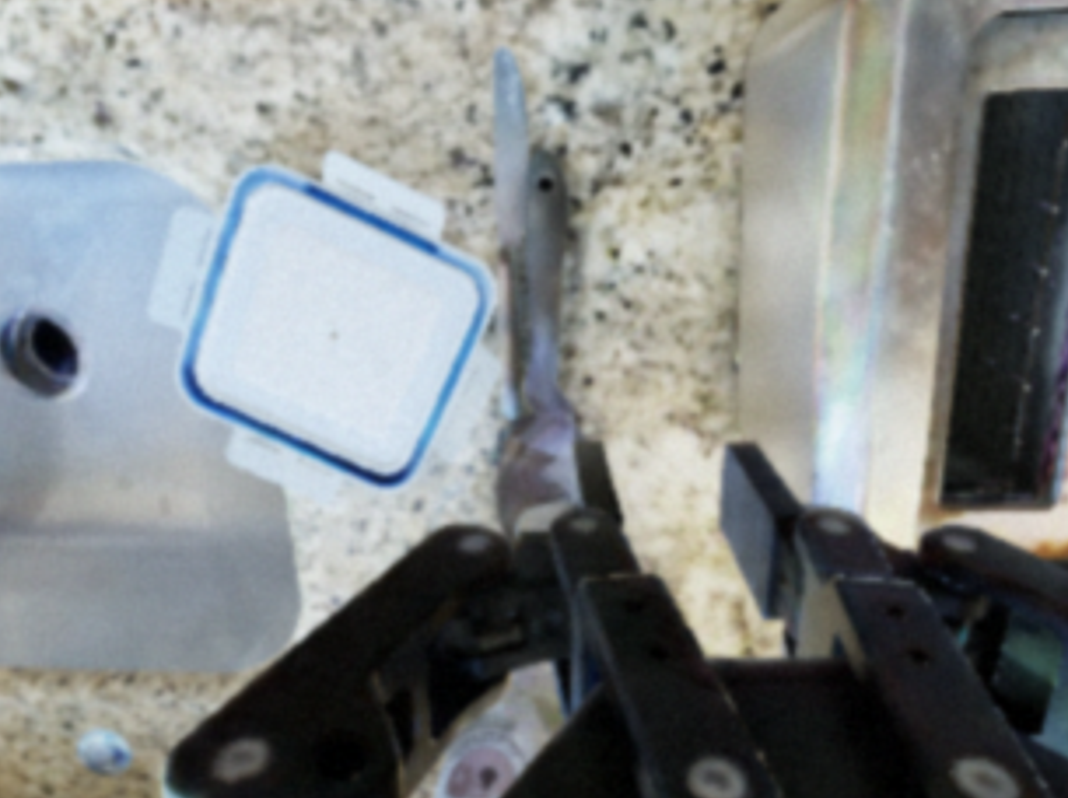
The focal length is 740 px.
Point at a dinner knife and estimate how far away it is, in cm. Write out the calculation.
Position in the image: (509, 337)
Endpoints: (511, 49), (511, 419)
Size in the image = 419 − 49 = 370 px
Physical size ≈ 21.7 cm
Depth = focal length × physical size / size in the image = 740 × 21.7 / 370 = 43.4 cm
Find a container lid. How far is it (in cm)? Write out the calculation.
Position in the image: (358, 397)
Endpoints: (242, 172), (416, 471)
Size in the image = √((416 − 242)² + (471 − 172)²) = 346 px
Physical size ≈ 21.1 cm
Depth = focal length × physical size / size in the image = 740 × 21.1 / 346 = 45.1 cm
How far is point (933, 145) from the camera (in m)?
0.227
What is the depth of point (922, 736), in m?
0.075
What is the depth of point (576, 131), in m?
0.423
